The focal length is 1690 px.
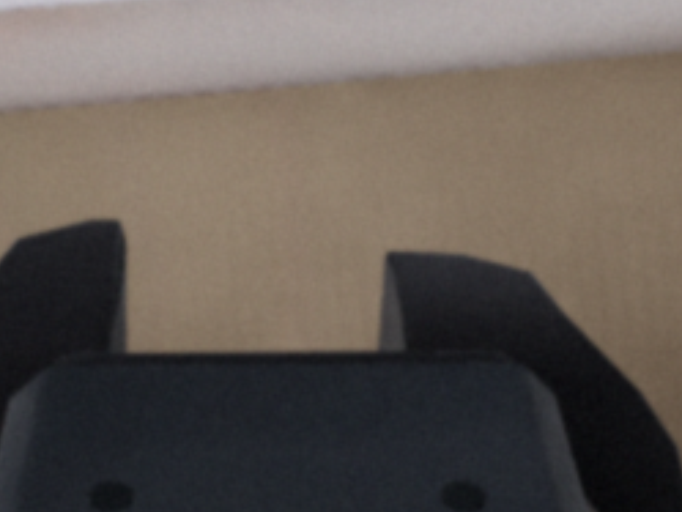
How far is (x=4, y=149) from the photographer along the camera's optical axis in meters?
0.29

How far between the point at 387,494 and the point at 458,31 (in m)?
0.17

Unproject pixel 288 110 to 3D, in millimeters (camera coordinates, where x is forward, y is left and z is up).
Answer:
(289, 9, 25)

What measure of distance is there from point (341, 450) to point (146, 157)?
0.21m

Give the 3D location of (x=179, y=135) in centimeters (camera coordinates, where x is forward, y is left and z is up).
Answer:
(29.0, 2.8, 2.1)

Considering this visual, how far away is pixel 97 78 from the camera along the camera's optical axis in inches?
10.32

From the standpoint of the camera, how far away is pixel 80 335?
0.13m

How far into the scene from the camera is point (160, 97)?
0.29 meters

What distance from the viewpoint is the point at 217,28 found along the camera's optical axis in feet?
0.73

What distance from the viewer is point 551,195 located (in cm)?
28.8

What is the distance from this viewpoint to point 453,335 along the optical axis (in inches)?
5.43

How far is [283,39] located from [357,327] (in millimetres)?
66

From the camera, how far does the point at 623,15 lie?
24.4 centimetres

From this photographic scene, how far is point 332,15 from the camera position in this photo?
221 millimetres

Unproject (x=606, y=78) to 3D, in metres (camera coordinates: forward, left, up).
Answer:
(0.288, -0.045, 0.030)
